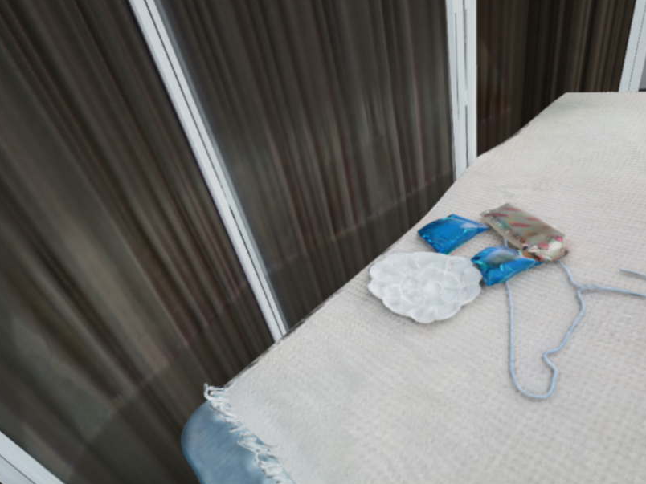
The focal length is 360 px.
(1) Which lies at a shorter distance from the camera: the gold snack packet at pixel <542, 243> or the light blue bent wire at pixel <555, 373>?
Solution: the light blue bent wire
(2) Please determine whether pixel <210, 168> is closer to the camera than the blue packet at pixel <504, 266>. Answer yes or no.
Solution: no
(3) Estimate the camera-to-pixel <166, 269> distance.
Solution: 28.4 inches
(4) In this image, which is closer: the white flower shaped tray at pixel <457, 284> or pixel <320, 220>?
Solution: the white flower shaped tray at pixel <457, 284>
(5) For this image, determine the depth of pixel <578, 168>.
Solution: 33.1 inches
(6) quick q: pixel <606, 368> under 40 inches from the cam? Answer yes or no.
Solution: yes
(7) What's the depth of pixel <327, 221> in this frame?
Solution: 38.0 inches
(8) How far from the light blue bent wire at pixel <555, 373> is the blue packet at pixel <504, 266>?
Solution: 7.1 inches
